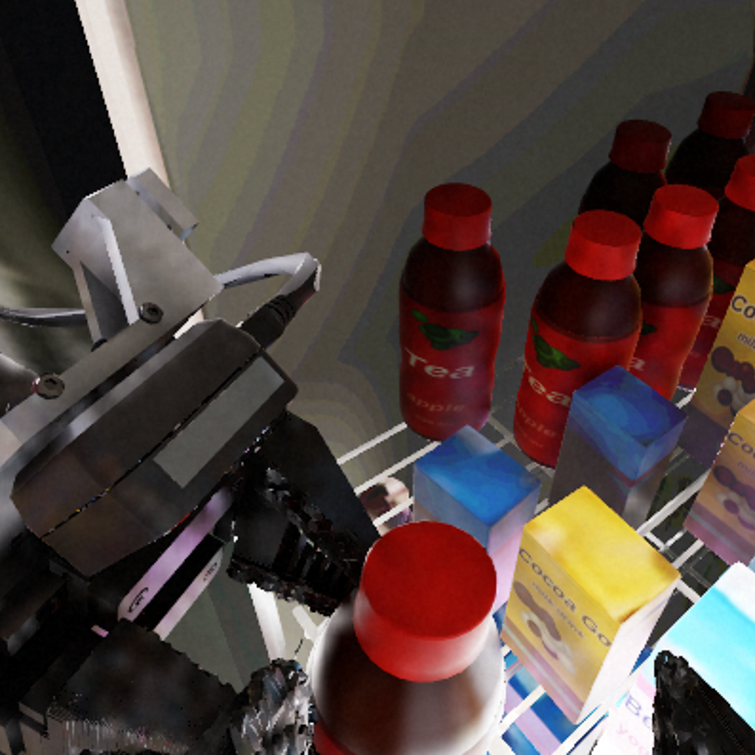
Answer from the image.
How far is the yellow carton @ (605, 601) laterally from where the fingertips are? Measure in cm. 4.1 centimetres right
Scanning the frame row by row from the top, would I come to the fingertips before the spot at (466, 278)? no
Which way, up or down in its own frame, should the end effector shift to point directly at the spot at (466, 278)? down
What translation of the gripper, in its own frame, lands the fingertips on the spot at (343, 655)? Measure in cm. 3.0 centimetres left, then 4.8 centimetres down, then 4.8 centimetres forward
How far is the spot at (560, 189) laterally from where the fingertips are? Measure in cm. 4.7 centimetres right
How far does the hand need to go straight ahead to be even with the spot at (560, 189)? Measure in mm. 321 millimetres
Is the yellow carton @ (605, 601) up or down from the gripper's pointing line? down
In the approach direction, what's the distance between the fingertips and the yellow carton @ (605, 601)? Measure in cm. 10.0 centimetres
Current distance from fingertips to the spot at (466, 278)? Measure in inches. 8.9 inches
